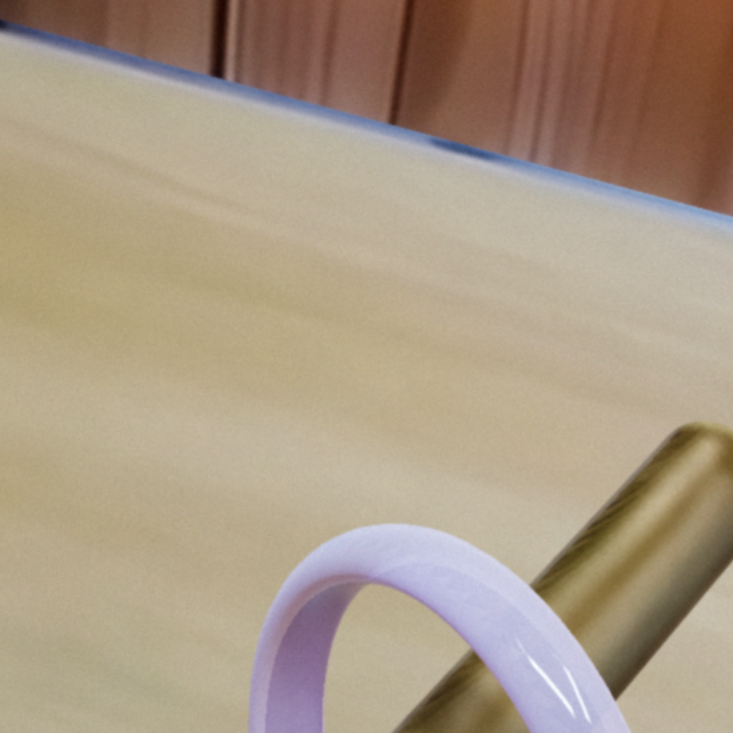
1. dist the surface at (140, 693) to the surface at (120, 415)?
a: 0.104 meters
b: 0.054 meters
a
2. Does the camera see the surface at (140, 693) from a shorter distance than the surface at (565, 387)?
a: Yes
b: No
a
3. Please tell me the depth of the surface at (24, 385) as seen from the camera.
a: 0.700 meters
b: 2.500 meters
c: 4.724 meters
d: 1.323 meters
a
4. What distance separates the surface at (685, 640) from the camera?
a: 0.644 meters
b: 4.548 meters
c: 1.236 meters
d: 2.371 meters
a
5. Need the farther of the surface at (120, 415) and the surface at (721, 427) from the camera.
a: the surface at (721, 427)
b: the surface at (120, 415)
b
